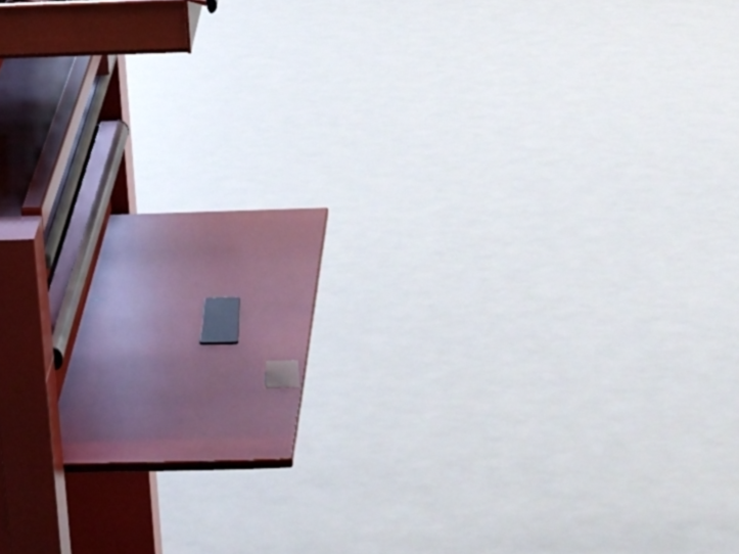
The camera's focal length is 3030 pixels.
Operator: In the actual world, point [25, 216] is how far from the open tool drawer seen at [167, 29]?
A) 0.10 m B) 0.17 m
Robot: B
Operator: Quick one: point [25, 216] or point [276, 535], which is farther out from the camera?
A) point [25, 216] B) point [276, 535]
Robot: B
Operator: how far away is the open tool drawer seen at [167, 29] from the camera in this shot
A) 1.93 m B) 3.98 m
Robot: A
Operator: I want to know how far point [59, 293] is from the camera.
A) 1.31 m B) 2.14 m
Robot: B
